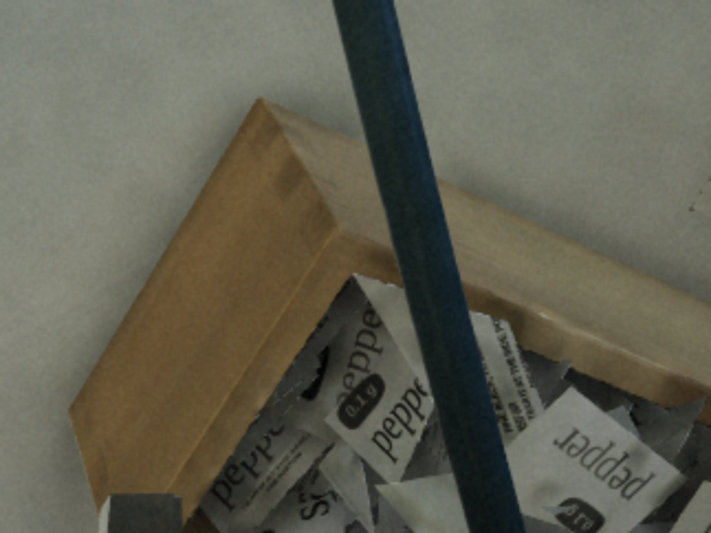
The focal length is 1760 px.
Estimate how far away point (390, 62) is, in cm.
24.3
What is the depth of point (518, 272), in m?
0.373
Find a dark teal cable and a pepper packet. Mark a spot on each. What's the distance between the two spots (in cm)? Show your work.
Dark teal cable: pixel (494, 509), depth ≈ 26.3 cm
Pepper packet: pixel (606, 461), depth ≈ 35.8 cm
Gap in the image plane ≈ 4.2 cm
Depth gap = 35.8 - 26.3 = 9.5 cm
Straight-line distance = √(gap in the image plane² + depth gap²) = √(4.2² + 9.5²) = 10.4 cm
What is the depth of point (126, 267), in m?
0.403
